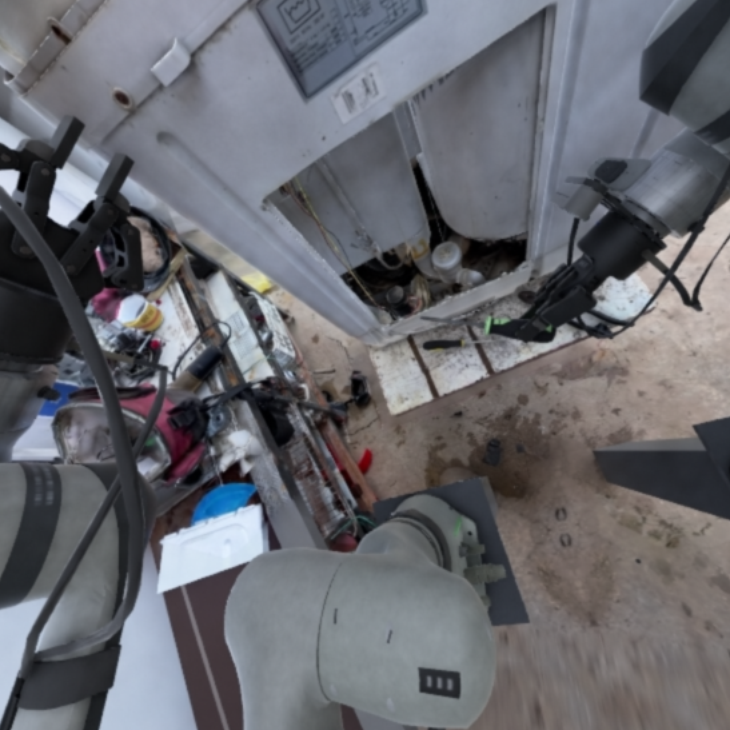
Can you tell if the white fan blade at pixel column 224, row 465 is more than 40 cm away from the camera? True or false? True
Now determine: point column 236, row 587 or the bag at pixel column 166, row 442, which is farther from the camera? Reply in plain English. The bag at pixel column 166, row 442 is the more distant one.
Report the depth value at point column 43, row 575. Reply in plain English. Depth: 20.2 cm.
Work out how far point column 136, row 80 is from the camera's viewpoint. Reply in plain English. Approximately 25.5 cm.
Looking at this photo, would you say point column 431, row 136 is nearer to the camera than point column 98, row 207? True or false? False
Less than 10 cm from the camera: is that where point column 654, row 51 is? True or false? False
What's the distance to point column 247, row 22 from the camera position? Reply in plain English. Somewhere near 24.2 cm.
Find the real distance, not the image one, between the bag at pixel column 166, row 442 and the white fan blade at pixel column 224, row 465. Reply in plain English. It comes to 16.4 cm.
